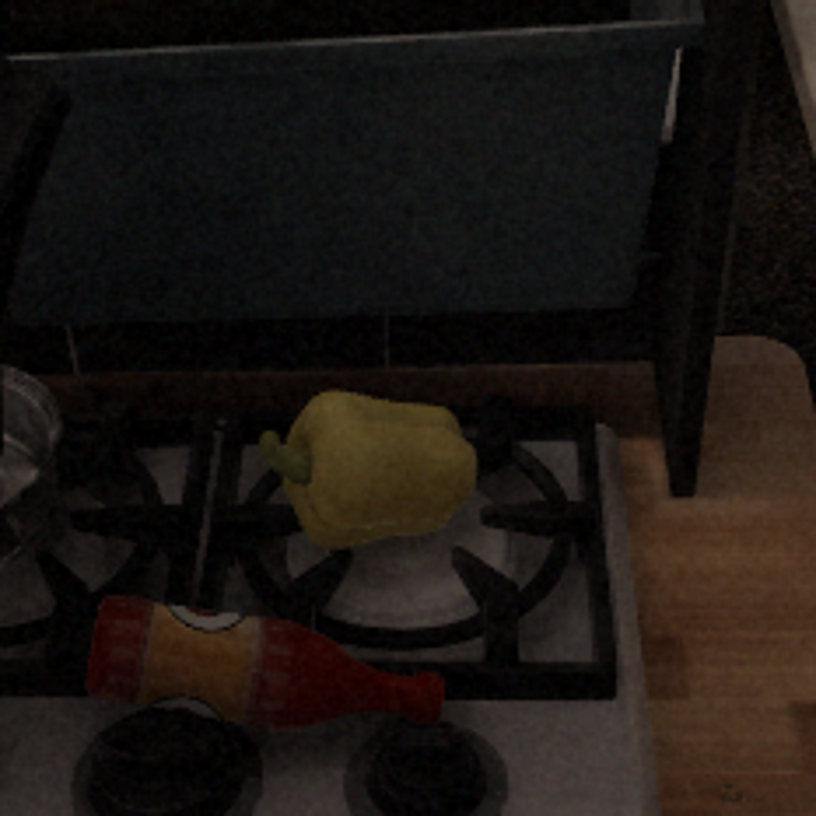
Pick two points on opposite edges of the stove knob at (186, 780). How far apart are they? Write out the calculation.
True size ≈ 4.6 cm
Opposite edges: (91, 761), (241, 791)
Size in the image = sqrt((241 - 91)^2 + (791 - 761)^2) = 153 px
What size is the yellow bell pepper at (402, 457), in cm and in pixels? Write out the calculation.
True size ≈ 6.2 cm
Opposite edges: (284, 479), (472, 445)
Size in the image = sqrt((472 - 284)^2 + (479 - 445)^2) = 191 px
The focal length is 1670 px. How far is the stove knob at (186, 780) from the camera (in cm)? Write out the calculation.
Distance = focal length * true size / size in the image = 1670 * 4.6 / 153 = 50.2 cm
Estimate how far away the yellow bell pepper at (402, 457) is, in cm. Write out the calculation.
Distance = focal length * true size / size in the image = 1670 * 6.2 / 191 = 54.2 cm
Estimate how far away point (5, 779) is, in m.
0.522
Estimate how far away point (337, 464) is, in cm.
52.0
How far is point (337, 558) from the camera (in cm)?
54.7
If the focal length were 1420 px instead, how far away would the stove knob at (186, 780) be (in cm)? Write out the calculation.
Distance = focal length * true size / size in the image = 1420 * 4.6 / 153 = 42.7 cm
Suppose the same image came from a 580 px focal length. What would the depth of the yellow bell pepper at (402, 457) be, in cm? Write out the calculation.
Distance = focal length * true size / size in the image = 580 * 6.2 / 191 = 18.8 cm
